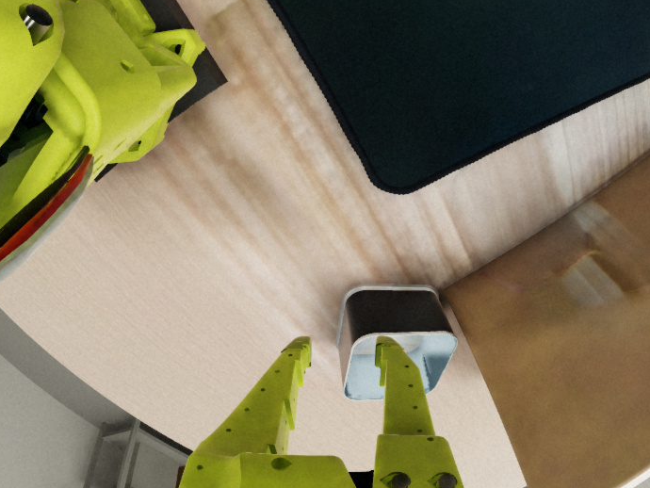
Which of these two is further from the camera: the surface at 621,424, the surface at 649,86?
The surface at 649,86

Which of these two is further from the camera: the surface at 100,359, the surface at 620,16?
The surface at 100,359

Which of these two is further from the camera: the surface at 630,311, the surface at 328,292?
The surface at 328,292

The surface at 529,239 — depth?
19.6 centimetres

